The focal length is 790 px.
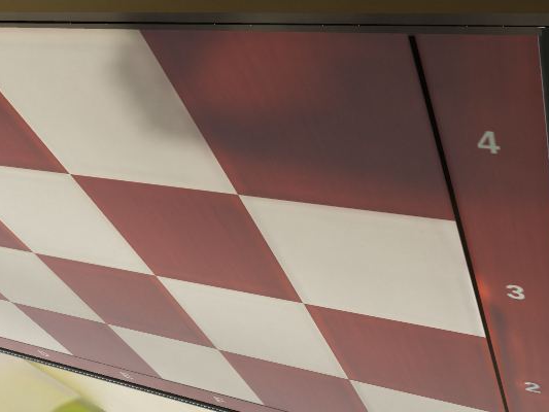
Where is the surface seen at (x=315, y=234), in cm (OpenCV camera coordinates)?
(0.7, 0.5, 12.5)

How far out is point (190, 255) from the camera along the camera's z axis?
0.494ft

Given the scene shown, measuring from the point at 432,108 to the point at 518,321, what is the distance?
0.050m

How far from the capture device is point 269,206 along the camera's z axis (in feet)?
0.404

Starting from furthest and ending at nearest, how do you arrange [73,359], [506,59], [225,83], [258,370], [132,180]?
[73,359], [258,370], [132,180], [225,83], [506,59]

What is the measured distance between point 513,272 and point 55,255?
0.349 feet

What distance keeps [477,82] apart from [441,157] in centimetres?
1.5

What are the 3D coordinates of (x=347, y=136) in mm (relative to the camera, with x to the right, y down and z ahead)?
(9, -9, 100)

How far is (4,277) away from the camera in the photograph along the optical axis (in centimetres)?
20.6

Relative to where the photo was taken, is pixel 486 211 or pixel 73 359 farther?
pixel 73 359

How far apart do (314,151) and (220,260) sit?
0.154 feet

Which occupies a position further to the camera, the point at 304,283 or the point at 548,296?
the point at 304,283

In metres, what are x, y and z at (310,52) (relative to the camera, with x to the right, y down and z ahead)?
(0.004, -0.018, 0.090)

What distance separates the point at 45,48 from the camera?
0.109 metres

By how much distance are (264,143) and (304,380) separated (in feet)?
0.309

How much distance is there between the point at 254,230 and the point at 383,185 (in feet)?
0.103

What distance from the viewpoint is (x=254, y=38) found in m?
0.091

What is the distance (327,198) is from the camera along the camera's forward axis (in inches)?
4.52

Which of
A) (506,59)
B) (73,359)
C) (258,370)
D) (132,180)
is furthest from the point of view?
(73,359)

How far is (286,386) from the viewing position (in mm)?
197

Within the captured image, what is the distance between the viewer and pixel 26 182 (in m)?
0.150

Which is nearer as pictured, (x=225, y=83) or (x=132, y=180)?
(x=225, y=83)

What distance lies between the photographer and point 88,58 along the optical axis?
0.351 ft
